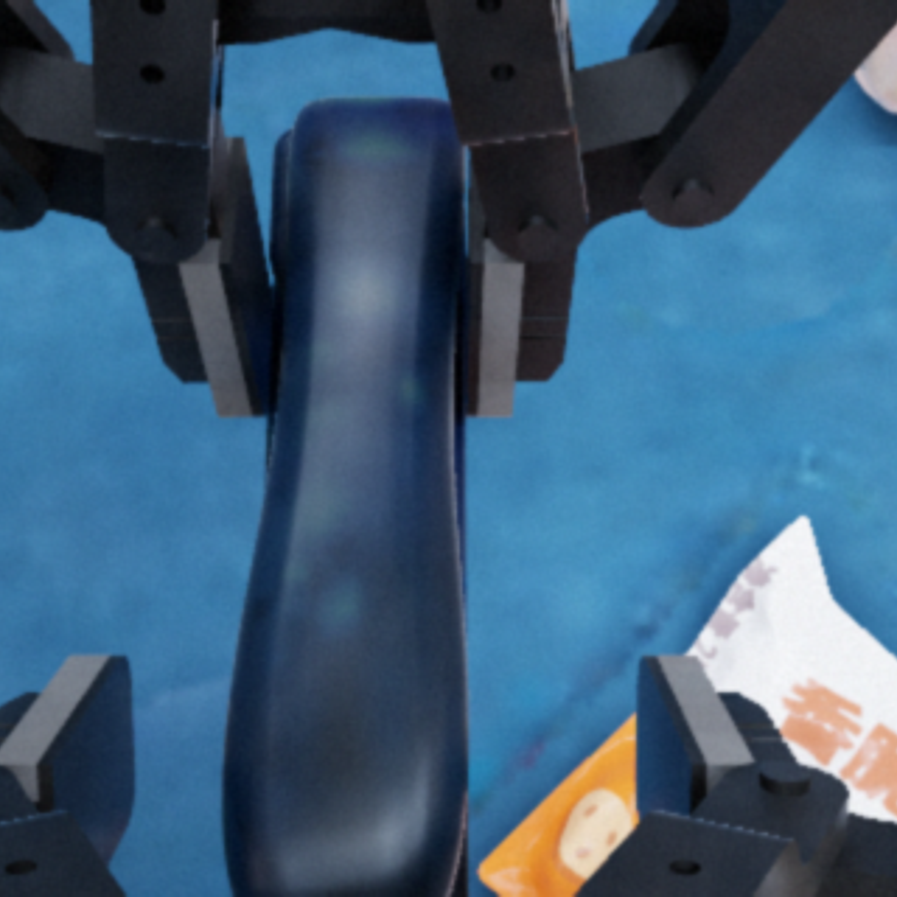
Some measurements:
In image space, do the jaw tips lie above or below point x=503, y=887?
above
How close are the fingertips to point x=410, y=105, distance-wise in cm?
roughly 8.6 cm
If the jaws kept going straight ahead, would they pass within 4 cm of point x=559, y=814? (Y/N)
N
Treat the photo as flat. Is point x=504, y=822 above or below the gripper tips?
below
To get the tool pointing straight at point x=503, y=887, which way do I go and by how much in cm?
right 2.0 cm; down 7.2 cm
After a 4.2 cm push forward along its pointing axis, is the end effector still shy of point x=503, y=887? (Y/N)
Y
